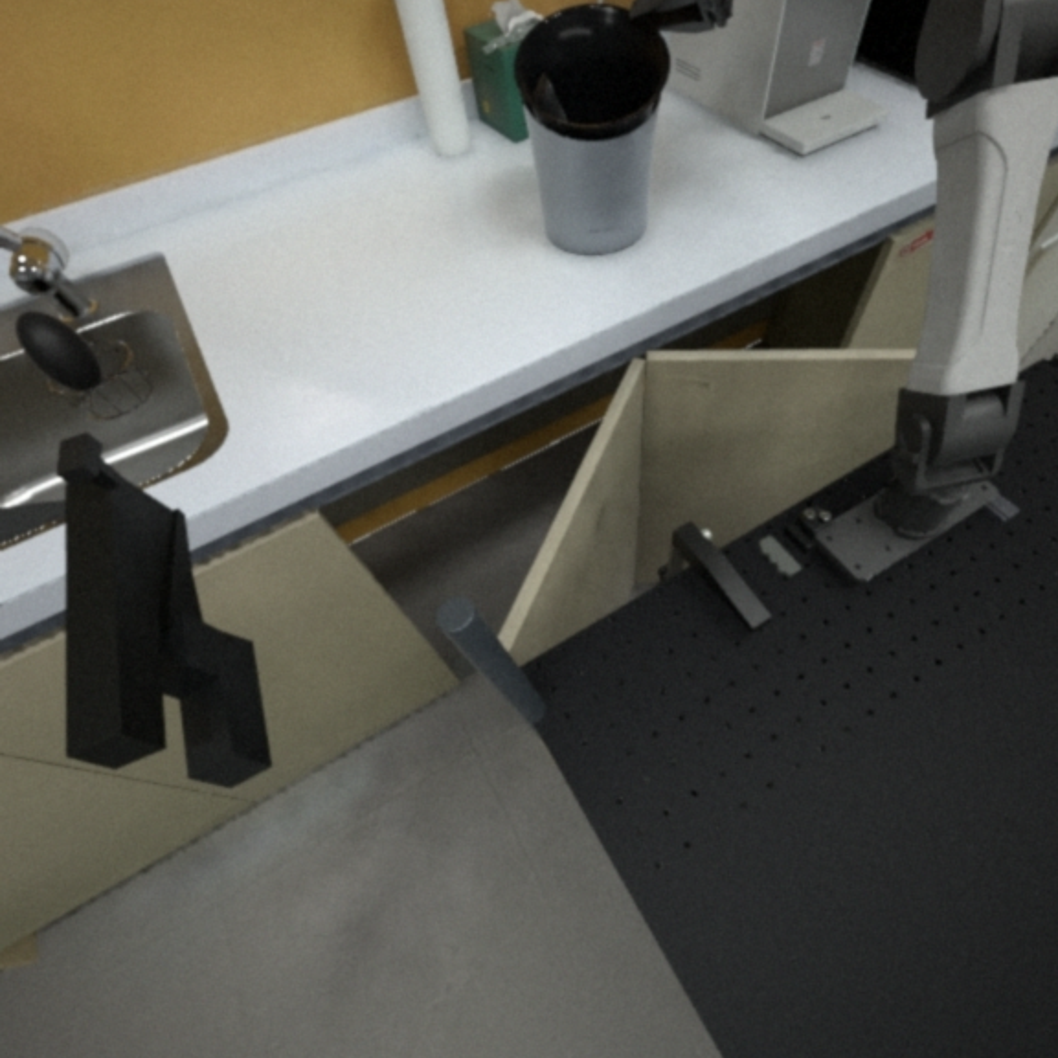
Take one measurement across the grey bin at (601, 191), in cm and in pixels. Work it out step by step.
Actual size ≈ 14.3 cm
Opposite edges: (536, 177), (651, 173)
Apparent size = √((651 − 536)² + (177 − 173)²) = 115 px
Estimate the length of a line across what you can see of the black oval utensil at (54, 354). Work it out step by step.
Actual size ≈ 6.0 cm
Opposite edges: (40, 369), (76, 332)
Apparent size = √((76 − 40)² + (369 − 332)²) = 52 px
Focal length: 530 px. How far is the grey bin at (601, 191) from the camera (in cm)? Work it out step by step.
Distance = focal length × actual size / apparent size = 530 × 14.3 / 115 = 65.9 cm
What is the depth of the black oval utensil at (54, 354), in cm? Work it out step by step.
Distance = focal length × actual size / apparent size = 530 × 6.0 / 52 = 61.2 cm
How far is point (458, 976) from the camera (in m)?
1.033
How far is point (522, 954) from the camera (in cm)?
104.4
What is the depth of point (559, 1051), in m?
0.971
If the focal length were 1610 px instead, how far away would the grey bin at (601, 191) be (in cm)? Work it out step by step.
Distance = focal length × actual size / apparent size = 1610 × 14.3 / 115 = 200.2 cm
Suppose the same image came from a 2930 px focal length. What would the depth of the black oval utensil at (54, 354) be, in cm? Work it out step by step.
Distance = focal length × actual size / apparent size = 2930 × 6.0 / 52 = 338.1 cm
